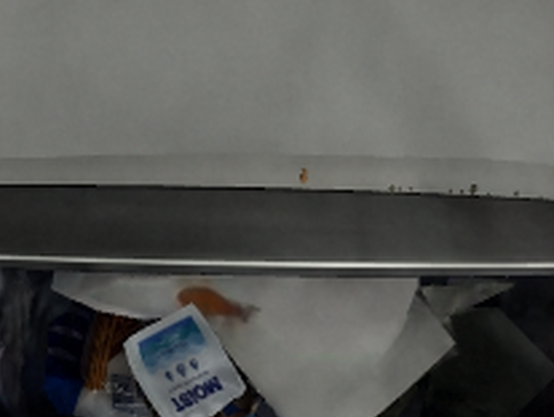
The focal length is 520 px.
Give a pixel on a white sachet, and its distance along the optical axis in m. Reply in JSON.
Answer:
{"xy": [156, 356], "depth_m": 0.247}

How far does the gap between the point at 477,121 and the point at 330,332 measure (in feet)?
0.53

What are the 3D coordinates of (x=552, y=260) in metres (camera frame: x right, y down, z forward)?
(0.070, 0.012, 0.120)

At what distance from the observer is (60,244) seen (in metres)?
0.10

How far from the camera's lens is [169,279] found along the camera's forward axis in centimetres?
24.9

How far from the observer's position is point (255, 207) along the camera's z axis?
4.37 inches

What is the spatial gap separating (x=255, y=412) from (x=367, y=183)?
0.614 feet

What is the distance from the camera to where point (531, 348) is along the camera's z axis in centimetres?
24.3

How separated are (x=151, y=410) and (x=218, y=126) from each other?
0.21 m

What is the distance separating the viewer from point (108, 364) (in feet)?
0.89

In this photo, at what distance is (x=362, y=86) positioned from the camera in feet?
0.38

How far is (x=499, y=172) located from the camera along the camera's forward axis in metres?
0.12

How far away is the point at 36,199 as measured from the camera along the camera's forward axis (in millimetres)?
105

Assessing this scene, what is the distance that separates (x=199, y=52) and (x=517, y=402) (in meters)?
0.28

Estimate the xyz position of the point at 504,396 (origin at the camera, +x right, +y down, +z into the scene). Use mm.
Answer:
(141, 111, 285)
